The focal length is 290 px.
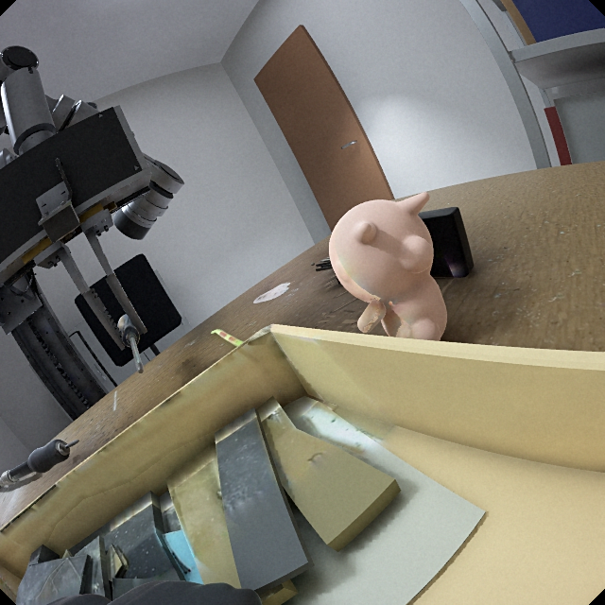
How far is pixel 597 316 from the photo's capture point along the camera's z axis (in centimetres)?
7.6

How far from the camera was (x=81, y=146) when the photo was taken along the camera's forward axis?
0.15 m

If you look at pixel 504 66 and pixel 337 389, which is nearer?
pixel 337 389

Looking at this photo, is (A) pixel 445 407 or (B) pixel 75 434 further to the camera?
(B) pixel 75 434

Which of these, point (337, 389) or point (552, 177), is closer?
point (337, 389)

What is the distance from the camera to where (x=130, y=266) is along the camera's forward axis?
122.2 centimetres

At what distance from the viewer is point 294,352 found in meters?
0.12

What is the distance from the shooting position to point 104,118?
0.529ft

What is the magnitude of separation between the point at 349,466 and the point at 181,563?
2.65 inches

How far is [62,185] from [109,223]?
0.05m

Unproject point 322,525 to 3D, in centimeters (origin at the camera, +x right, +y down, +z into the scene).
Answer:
(0.5, 5.9, 6.0)

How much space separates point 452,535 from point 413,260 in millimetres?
89

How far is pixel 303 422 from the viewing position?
11.5 cm

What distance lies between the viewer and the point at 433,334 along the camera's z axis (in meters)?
0.10

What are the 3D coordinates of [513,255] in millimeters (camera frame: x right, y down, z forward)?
(140, -31, 152)

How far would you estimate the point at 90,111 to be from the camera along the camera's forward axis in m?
0.21

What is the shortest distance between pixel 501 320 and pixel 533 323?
0.02 meters
